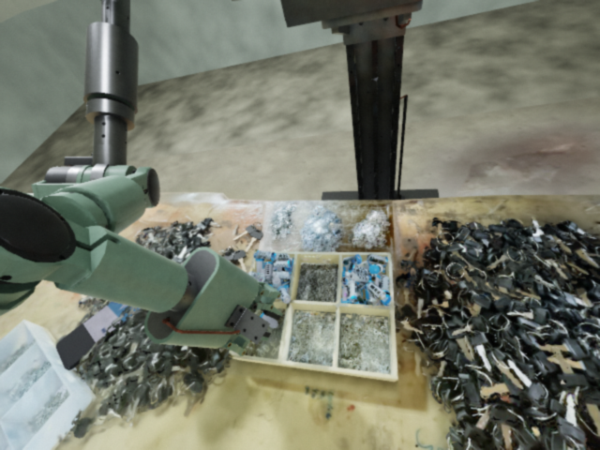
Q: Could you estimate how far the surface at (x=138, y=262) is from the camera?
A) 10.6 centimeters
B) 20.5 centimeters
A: B
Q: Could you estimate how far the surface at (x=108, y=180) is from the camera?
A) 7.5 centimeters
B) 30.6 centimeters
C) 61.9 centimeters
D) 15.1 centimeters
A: B
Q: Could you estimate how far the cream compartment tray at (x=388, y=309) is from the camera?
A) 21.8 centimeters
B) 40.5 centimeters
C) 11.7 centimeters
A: B
